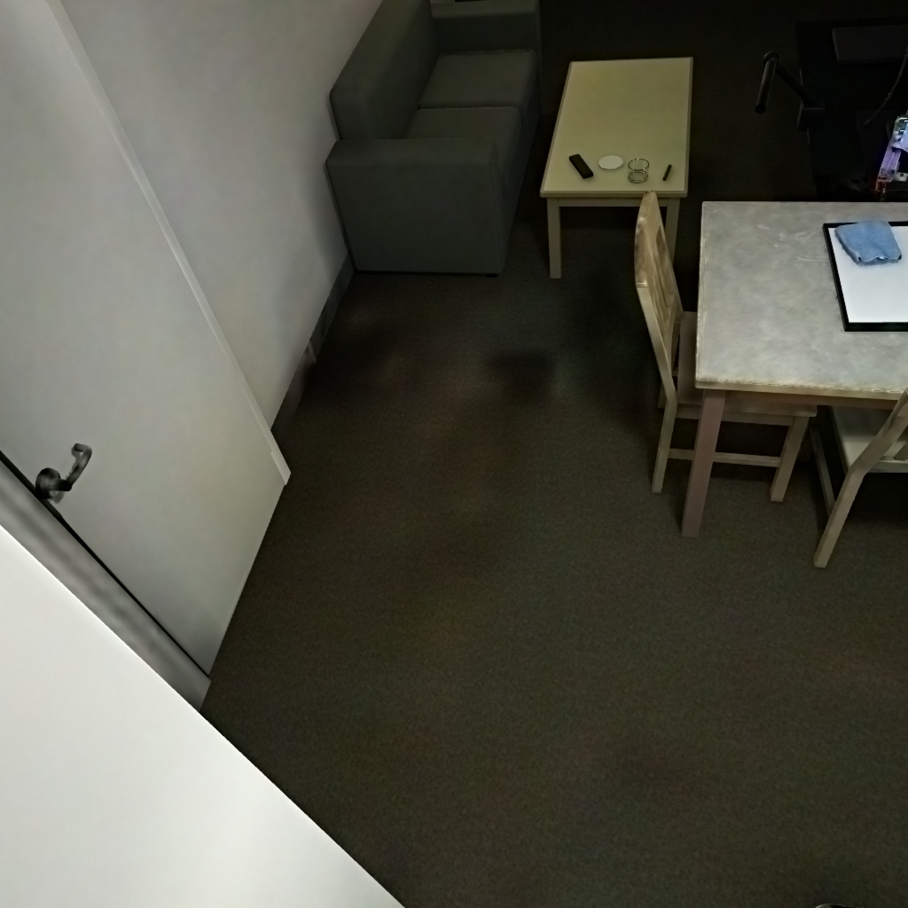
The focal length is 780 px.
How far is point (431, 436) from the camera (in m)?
2.955
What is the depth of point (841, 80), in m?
2.762
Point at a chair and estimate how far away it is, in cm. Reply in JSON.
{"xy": [648, 248], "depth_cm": 213.9}
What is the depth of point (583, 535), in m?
2.598
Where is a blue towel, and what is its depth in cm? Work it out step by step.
Position in the image: (881, 246)
Opposite edges: (845, 245), (896, 240)
Span in the image = √((896 - 845)² + (245 - 240)²) = 51 px
Real span ≈ 13.4 cm
Depth = focal length · real span / span in the image = 780 · 13.4 / 51 = 204.9 cm
